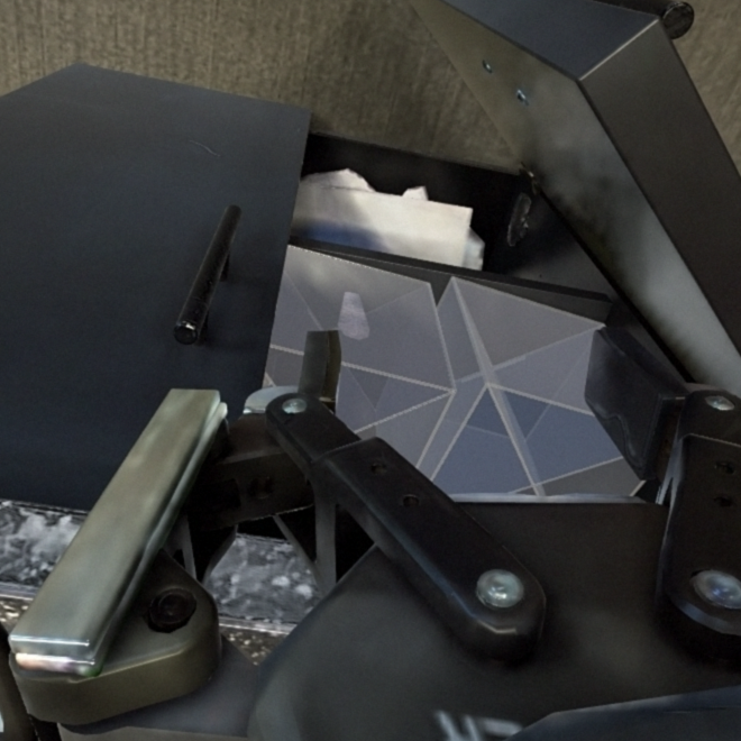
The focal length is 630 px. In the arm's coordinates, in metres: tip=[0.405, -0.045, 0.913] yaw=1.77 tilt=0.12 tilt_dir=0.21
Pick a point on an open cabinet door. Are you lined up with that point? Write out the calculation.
Open cabinet door: at (565, 48)
Spot straight below the gripper: (365, 24)
Error right in the picture ≈ 0.023 m
Error up in the picture ≈ 0.071 m, after correcting for the viewing angle (in raw pixels, the point is below the landing spot)
Picture right, in the arm's axes = (cos(yaw), sin(yaw)) = (cos(1.77), sin(1.77)) = (-0.198, 0.980)
Picture up, in the arm's axes = (-sin(yaw), cos(yaw)) = (-0.980, -0.198)
Move = error right · picture right + error up · picture up = 0.023 · (-0.198, 0.980) + 0.071 · (-0.980, -0.198) = (-0.074, 0.008) m
Goal = tip + move = (0.405, -0.045) + (-0.074, 0.008) = (0.331, -0.037) m
Distance to move = √((-0.074)² + 0.008²) = 0.074 m
Lined up (within 0.02 m)? 0.074 ≥ 0.02, so no
